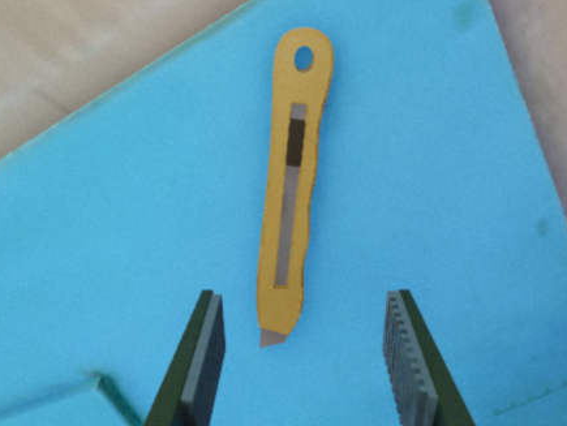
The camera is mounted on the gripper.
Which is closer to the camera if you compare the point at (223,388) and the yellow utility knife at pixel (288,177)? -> yellow utility knife at pixel (288,177)
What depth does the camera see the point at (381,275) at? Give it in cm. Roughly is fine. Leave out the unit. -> 22
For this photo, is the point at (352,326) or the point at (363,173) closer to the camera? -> point at (363,173)
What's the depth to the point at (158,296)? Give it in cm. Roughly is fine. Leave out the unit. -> 22
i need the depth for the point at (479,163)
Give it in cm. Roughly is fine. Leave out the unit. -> 19
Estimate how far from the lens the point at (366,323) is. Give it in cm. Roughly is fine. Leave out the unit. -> 23
